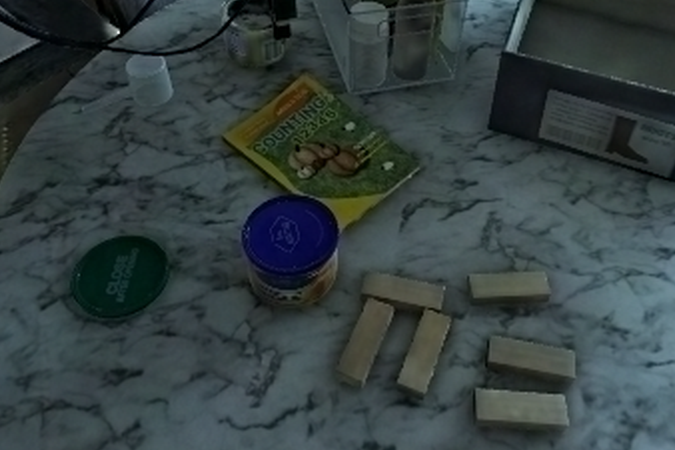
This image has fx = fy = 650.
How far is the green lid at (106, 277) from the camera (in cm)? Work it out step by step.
Physical size ≈ 9.0 cm
Endpoints: (71, 277), (169, 277)
Apparent size = 169 − 71 = 98 px
Distance = focal length × physical size ÷ apparent size = 650 × 9.0 ÷ 98 = 59.7 cm
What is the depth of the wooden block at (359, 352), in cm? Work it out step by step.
Physical size ≈ 7.7 cm
Endpoints: (347, 381), (381, 302)
Apparent size = √((381 − 347)² + (381 − 302)²) = 86 px
Distance = focal length × physical size ÷ apparent size = 650 × 7.7 ÷ 86 = 58.2 cm
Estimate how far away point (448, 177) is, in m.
0.729
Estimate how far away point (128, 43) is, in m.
0.861
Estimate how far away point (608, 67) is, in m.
0.882
